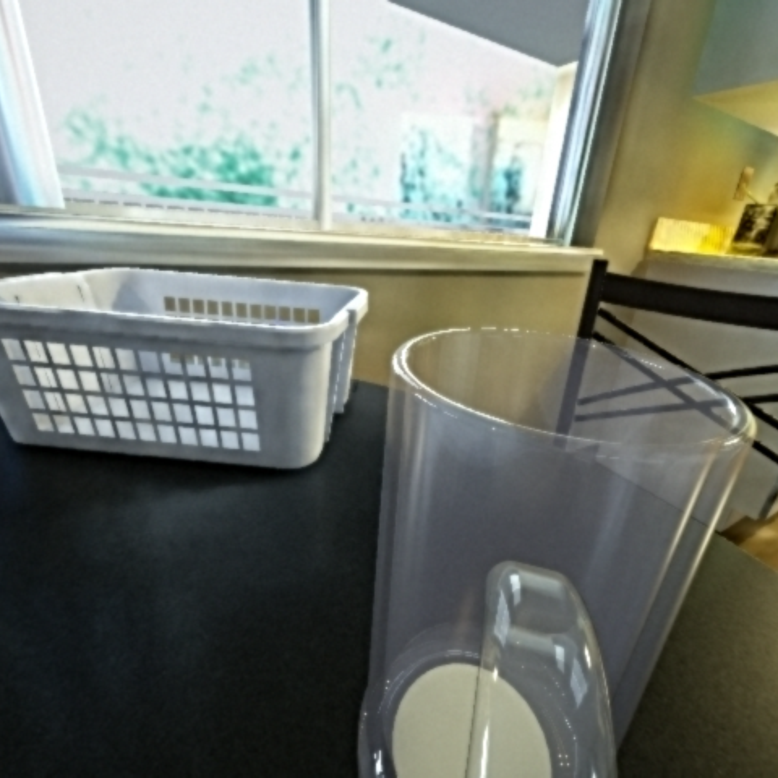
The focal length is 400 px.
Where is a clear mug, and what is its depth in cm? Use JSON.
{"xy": [480, 547], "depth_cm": 7.3}
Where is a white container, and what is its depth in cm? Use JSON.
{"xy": [89, 380], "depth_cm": 38.6}
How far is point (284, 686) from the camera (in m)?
0.170
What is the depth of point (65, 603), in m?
0.197
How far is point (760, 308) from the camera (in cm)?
64.8
